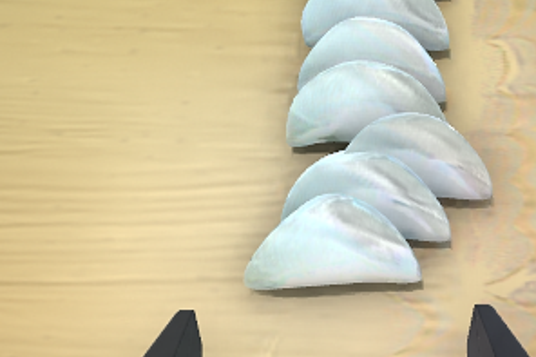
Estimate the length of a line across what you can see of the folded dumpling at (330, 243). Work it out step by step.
Actual size ≈ 2.4 cm
Edge pixels: (328, 194), (333, 284)
Size in the image = √((333 − 328)² + (284 − 194)²) = 90 px
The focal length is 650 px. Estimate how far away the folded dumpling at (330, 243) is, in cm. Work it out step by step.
Distance = focal length × actual size ÷ size in the image = 650 × 2.4 ÷ 90 = 17.3 cm
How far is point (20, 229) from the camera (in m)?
0.187
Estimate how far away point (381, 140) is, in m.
0.170
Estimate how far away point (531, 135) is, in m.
0.190
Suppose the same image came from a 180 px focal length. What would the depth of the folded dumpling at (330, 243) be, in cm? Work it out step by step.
Distance = focal length × actual size ÷ size in the image = 180 × 2.4 ÷ 90 = 4.8 cm
